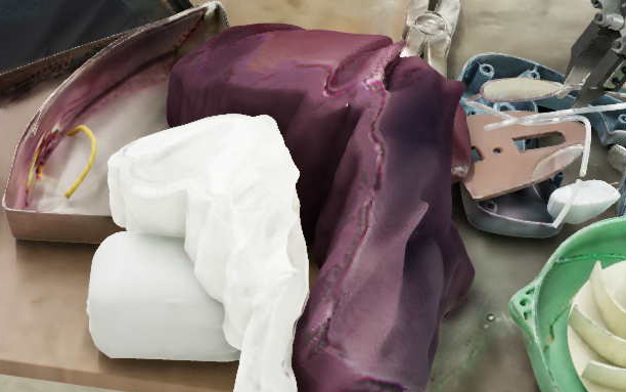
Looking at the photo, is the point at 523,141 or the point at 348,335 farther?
the point at 523,141

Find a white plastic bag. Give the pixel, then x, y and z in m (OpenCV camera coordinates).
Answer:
(177,268), at (-0.080, 0.043, 0.700)

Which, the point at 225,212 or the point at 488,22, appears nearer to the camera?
the point at 225,212

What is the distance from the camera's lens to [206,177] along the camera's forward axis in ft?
2.242

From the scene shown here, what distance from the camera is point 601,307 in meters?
0.759

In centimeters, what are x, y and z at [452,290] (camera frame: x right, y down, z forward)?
(9.1, 6.2, 77.7)

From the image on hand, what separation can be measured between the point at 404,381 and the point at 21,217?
268 mm

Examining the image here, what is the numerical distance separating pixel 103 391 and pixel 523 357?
0.694 m

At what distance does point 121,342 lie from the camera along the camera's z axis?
713 mm

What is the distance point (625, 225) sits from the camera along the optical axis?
79.5cm

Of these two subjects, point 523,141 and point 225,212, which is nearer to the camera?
point 225,212

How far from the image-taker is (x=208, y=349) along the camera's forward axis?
2.370ft

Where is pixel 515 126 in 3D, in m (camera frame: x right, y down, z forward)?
(0.147, -0.051, 0.858)

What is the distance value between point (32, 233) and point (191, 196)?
159mm

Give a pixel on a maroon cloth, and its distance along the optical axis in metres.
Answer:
[349, 129], 0.732 metres

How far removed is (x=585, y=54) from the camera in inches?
31.09

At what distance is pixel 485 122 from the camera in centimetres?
85.9

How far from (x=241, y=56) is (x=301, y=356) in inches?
8.43

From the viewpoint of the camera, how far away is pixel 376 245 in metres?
0.694
